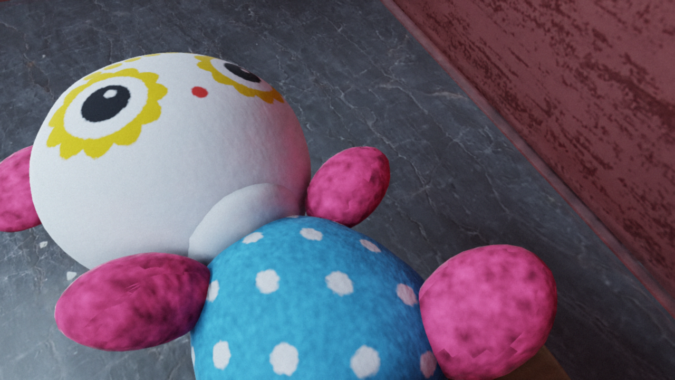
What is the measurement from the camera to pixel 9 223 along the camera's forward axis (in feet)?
0.512

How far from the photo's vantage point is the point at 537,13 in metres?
0.436

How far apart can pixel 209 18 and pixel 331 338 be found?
0.622 m

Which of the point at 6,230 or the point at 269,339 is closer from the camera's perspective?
the point at 269,339

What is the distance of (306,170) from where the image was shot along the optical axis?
171 millimetres

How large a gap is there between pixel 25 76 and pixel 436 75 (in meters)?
0.530

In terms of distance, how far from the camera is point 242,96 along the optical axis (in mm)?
155

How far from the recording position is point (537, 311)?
0.114 m

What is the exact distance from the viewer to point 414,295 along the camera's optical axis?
5.17 inches

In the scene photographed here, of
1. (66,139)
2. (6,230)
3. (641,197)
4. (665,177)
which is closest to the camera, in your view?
(66,139)

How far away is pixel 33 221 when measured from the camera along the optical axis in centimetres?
15.8

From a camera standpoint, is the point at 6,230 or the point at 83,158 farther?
the point at 6,230

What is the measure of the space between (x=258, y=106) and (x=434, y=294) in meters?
0.091

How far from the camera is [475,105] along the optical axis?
52.7cm

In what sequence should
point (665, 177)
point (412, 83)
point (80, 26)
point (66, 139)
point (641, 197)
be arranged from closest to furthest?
point (66, 139) < point (665, 177) < point (641, 197) < point (412, 83) < point (80, 26)

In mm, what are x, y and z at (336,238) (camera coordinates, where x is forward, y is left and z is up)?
(139, 0, -16)

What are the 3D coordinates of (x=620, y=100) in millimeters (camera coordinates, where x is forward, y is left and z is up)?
(380, -254, 81)

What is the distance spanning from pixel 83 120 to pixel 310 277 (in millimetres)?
89

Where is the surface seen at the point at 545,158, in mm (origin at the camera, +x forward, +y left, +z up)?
(496, -243, 37)

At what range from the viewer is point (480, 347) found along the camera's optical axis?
116 millimetres

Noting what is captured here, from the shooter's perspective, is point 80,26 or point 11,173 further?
point 80,26

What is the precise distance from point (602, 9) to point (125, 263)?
422 millimetres

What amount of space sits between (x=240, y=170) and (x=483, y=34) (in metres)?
0.476
